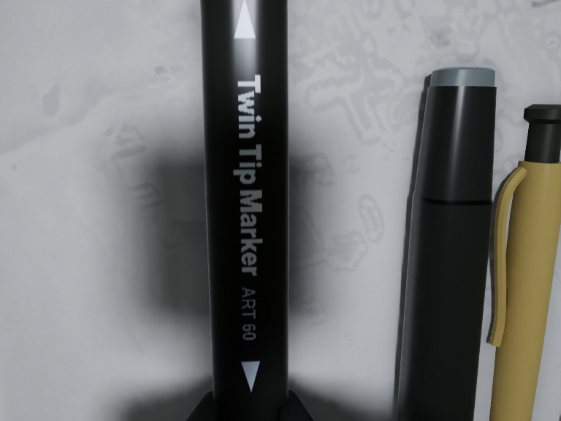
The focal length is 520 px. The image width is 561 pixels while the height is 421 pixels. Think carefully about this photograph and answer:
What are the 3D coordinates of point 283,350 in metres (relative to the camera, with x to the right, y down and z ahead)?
(0.001, 0.026, 0.096)

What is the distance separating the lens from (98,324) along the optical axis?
0.383 feet

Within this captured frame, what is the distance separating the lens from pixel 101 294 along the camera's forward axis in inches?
4.54

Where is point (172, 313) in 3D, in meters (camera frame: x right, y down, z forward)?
(-0.024, 0.023, 0.117)

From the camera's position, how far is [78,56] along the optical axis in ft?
0.34

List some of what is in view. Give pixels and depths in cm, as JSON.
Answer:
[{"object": "black marker", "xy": [244, 62], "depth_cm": 8.4}, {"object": "yellow pen", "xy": [530, 237], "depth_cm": 11.1}]

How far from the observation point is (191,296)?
0.381ft

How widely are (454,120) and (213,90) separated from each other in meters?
0.05

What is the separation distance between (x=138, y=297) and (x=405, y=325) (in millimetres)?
59

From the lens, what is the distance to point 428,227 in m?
0.10

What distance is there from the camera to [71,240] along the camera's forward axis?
113mm

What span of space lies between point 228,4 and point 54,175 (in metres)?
0.06

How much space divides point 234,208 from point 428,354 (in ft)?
0.17

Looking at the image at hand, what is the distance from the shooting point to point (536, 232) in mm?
110

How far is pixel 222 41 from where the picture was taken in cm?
8.3
